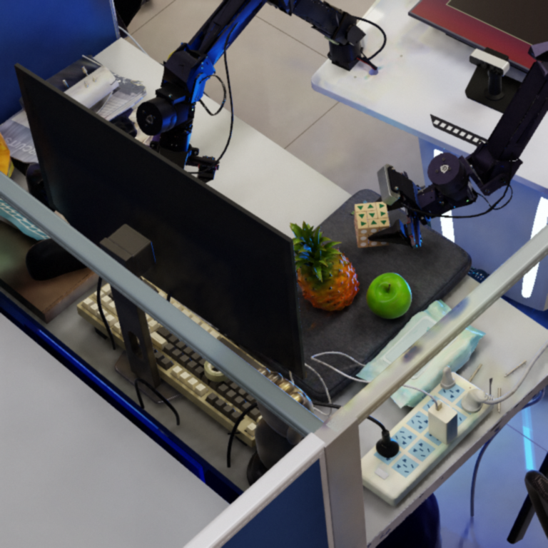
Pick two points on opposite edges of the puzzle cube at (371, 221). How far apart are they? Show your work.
Actual size ≈ 7.9 cm
Opposite edges: (370, 202), (374, 246)
Size in the image = √((374 - 370)² + (246 - 202)²) = 44 px
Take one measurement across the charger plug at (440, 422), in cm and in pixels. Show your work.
Actual size ≈ 5.0 cm
Opposite edges: (428, 422), (457, 422)
Size in the image = 457 - 428 = 29 px
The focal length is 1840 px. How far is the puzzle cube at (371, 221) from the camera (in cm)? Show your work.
Depth = focal length × actual size / size in the image = 1840 × 7.9 / 44 = 330.4 cm
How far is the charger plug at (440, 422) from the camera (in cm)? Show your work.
Depth = focal length × actual size / size in the image = 1840 × 5.0 / 29 = 317.2 cm
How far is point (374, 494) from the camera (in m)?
3.08
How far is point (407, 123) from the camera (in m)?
3.59
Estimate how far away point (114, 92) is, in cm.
366.3
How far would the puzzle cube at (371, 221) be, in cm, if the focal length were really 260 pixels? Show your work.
Depth = focal length × actual size / size in the image = 260 × 7.9 / 44 = 46.7 cm
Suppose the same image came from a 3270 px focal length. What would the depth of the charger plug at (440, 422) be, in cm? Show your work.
Depth = focal length × actual size / size in the image = 3270 × 5.0 / 29 = 563.8 cm
